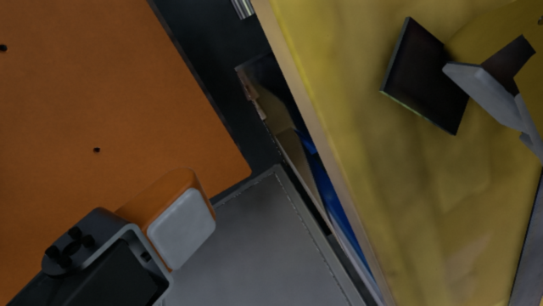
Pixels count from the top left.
[INFO] the spot at x=168, y=300 depth (from camera): 98.6 cm.
[INFO] the spot at x=305, y=237 depth (from camera): 93.1 cm.
[INFO] the spot at x=207, y=133 depth (from camera): 67.7 cm.
[INFO] the spot at x=206, y=114 depth (from camera): 65.7 cm.
[INFO] the spot at x=191, y=54 depth (from camera): 91.3 cm.
